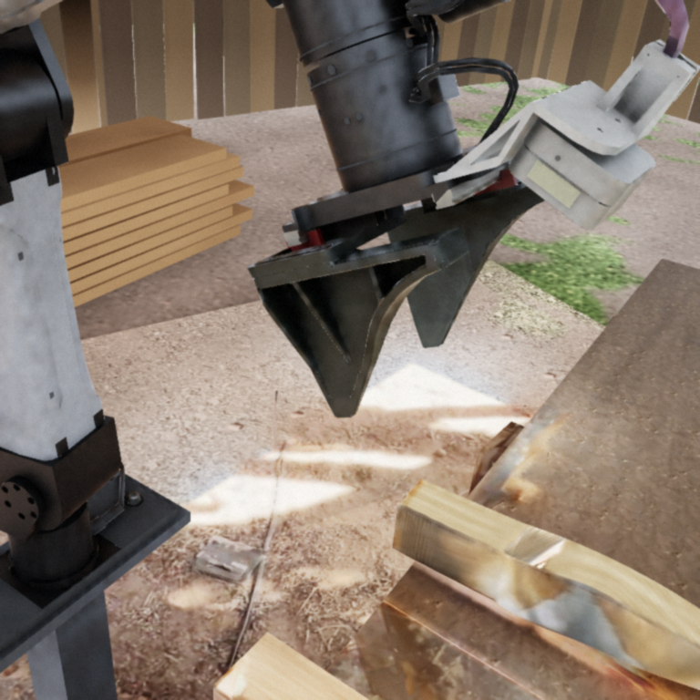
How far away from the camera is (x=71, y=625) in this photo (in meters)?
0.666

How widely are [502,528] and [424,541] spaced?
0.229 feet

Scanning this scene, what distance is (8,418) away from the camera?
53.8cm

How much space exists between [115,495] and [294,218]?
17.89 inches

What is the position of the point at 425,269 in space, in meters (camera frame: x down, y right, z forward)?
(-0.030, 0.028, 0.290)

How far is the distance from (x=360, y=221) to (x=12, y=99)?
0.770ft

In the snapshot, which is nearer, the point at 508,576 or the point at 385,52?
the point at 385,52

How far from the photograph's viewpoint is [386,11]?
0.317 metres

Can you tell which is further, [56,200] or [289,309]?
[56,200]

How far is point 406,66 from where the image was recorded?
12.72 inches

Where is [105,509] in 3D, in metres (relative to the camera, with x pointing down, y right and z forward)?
(0.143, -0.219, 0.698)

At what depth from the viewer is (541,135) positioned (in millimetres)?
283

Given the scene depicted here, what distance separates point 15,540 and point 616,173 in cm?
52.3

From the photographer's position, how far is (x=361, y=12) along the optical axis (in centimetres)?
31.5

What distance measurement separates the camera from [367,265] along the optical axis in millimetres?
305

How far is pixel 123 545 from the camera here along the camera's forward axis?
2.179 feet
